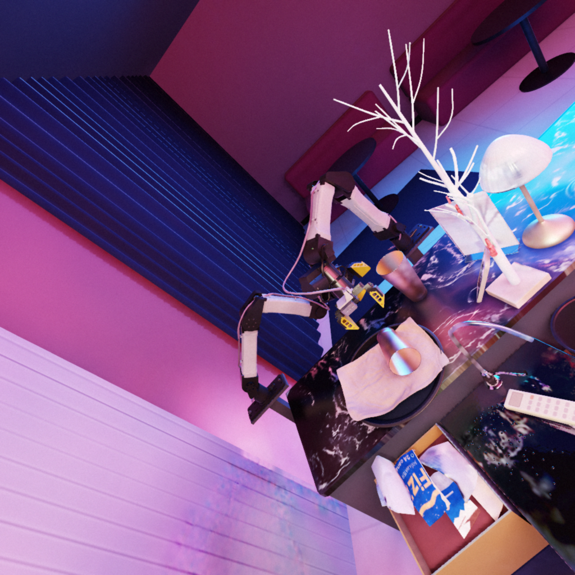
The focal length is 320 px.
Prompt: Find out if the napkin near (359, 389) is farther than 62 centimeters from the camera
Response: Yep.

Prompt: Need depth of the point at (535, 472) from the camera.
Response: 64.0 centimeters from the camera.

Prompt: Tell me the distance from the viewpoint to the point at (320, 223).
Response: Maybe 94.0 centimeters.

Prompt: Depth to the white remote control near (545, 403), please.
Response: Its depth is about 67.6 centimeters.

